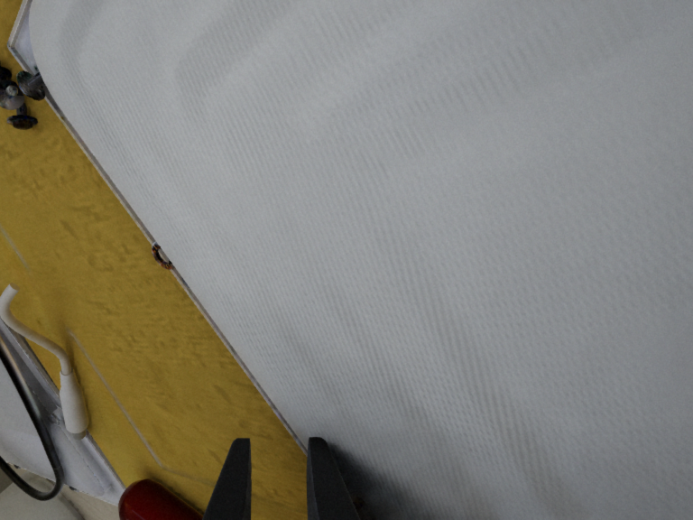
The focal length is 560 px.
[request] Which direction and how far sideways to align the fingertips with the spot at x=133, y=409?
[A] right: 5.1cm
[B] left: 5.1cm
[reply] B
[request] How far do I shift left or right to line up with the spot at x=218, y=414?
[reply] left: 1.7cm
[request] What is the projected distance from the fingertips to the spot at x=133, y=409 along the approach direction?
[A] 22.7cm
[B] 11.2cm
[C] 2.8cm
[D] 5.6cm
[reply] D
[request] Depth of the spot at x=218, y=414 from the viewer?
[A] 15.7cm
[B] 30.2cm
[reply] A
